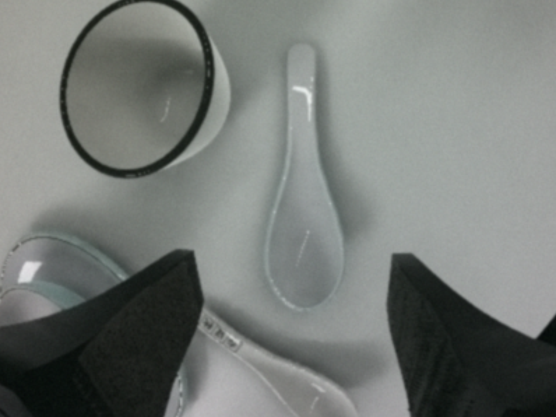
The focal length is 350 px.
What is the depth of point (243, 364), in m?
0.199
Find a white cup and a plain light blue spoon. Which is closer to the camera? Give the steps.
White cup: pixel (115, 100), depth ≈ 15.6 cm
Plain light blue spoon: pixel (296, 244), depth ≈ 18.9 cm
Comparison: 15.6 < 18.9
Answer: white cup
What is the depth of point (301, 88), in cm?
18.4
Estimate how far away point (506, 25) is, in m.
0.192
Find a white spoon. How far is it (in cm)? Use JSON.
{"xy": [331, 399], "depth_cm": 18.9}
